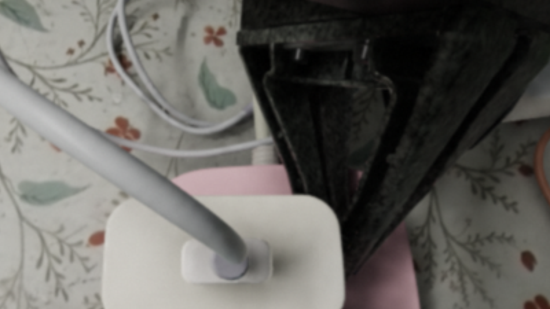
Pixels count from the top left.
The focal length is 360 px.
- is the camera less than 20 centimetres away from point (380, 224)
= yes
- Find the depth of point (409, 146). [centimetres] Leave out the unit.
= 8.5
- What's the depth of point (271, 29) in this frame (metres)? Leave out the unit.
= 0.102
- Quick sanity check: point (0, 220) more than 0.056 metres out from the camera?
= yes
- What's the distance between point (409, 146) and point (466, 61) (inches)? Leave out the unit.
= 0.8
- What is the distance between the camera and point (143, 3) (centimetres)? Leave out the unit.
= 18.3
